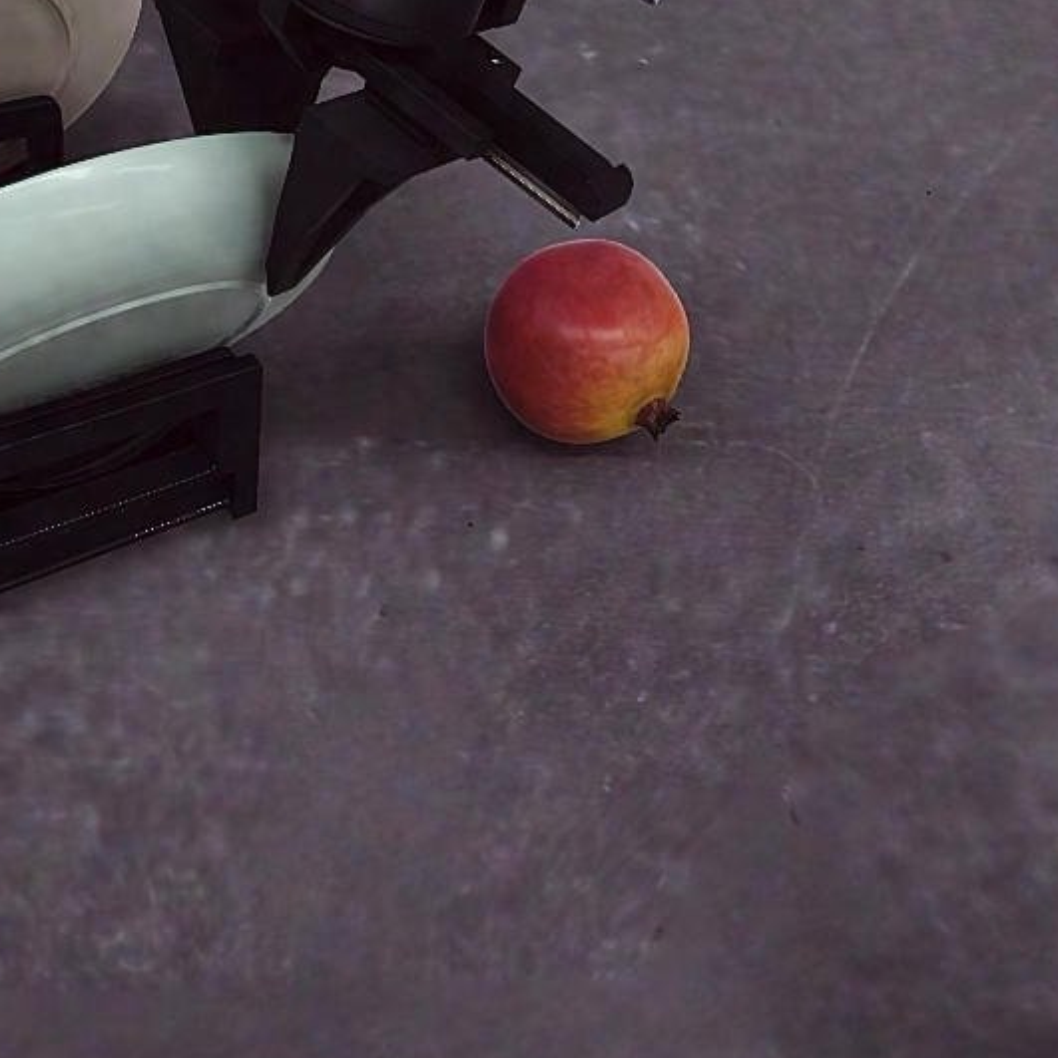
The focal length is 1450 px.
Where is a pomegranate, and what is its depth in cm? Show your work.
Pixel: (578, 353)
Opposite edges: (586, 239), (586, 444)
Span in pixels = 444 - 239 = 205 px
Real span ≈ 7.7 cm
Depth = focal length × real span / span in pixels = 1450 × 7.7 / 205 = 54.5 cm
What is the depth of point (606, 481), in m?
0.57
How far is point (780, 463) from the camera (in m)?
0.60
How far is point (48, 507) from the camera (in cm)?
48.6
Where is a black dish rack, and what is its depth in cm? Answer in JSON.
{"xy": [44, 505], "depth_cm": 48.6}
